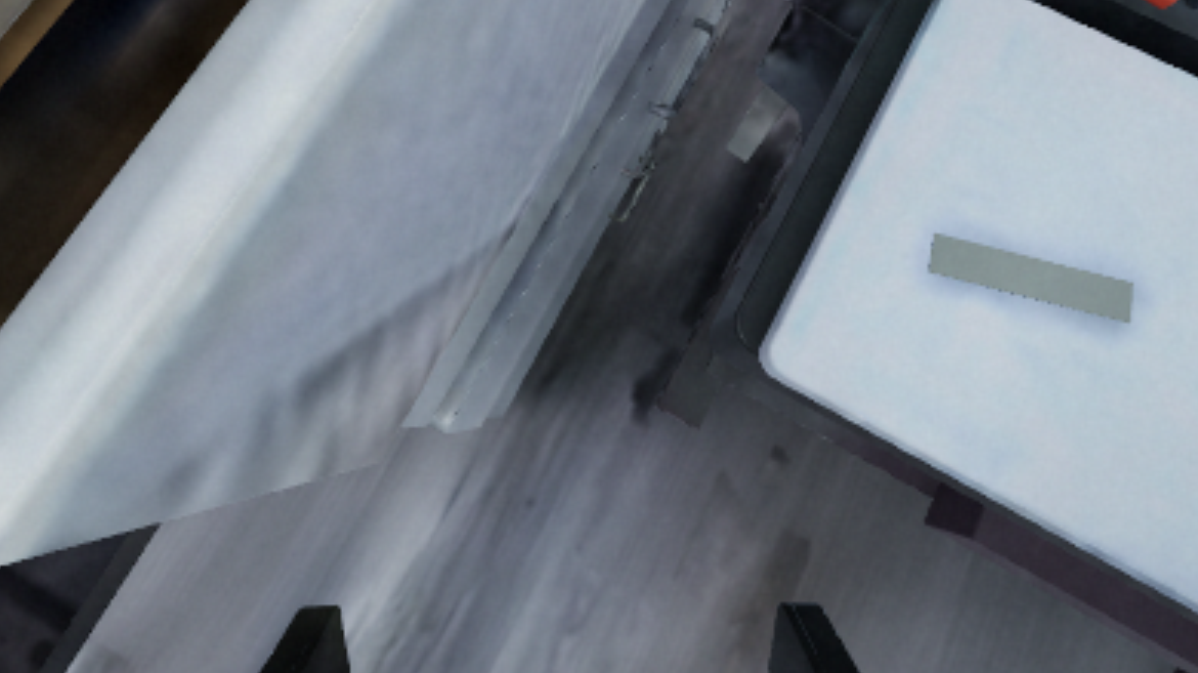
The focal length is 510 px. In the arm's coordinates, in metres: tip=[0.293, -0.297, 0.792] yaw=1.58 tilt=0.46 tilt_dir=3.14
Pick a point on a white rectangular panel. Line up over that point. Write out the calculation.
White rectangular panel: pixel (1110, 219)
Where the gripper would land: (568, 434)
Offset right in the image ≈ 0.163 m
Offset up in the image ≈ 0.095 m
Image right, in the arm's axes = (cos(yaw), sin(yaw)) = (cos(1.58), sin(1.58)) = (-0.009, 1.000)
Image up, in the arm's axes = (-sin(yaw), cos(yaw)) = (-1.000, -0.009)
Move = offset right * image right + offset up * image up = 0.163 * (-0.009, 1.000) + 0.095 * (-1.000, -0.009) = (-0.096, 0.162) m
Goal = tip + move = (0.293, -0.297) + (-0.096, 0.162) = (0.197, -0.135) m
Distance to move = sqrt((-0.096)^2 + 0.162^2) = 0.188 m
Lined up before moving (within 0.02 m)? 0.188 >= 0.02, so no
